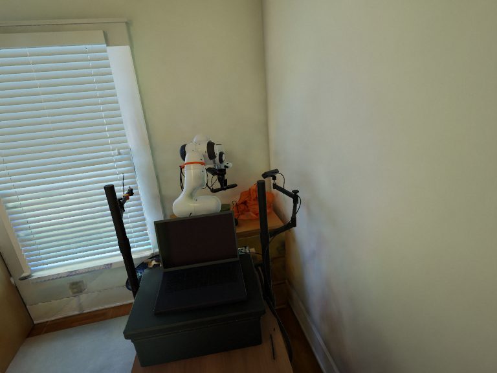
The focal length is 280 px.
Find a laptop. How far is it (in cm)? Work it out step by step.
Position in the image: (193, 269)
Edge pixels: (186, 216), (200, 308)
Apparent size = sqrt((200 - 186)^2 + (308 - 216)^2) = 93 px
Actual size ≈ 38.1 cm
Depth = focal length * actual size / apparent size = 280 * 38.1 / 93 = 114.7 cm
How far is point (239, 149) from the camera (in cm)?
224.4
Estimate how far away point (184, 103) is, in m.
2.04
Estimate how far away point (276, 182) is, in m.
2.22
